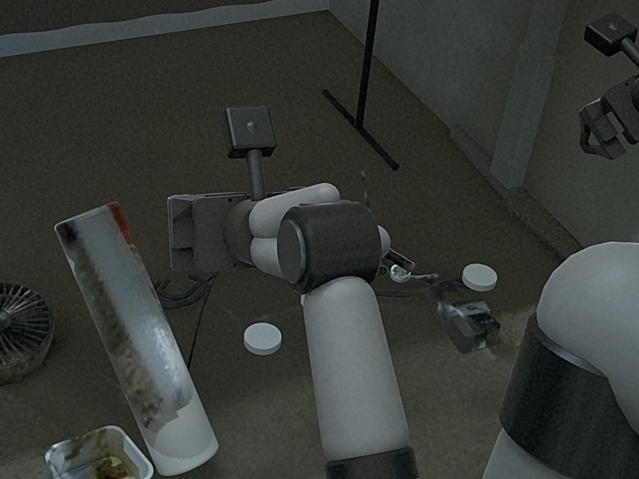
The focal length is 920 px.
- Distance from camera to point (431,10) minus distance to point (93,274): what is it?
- 3.6 feet
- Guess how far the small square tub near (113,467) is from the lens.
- 5.1 feet
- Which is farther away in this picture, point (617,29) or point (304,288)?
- Point (617,29)
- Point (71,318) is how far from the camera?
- 6.0 feet
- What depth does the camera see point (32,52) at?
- 8.8 feet
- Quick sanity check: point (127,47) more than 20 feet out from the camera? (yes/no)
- No
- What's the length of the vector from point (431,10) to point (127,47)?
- 3.0 feet
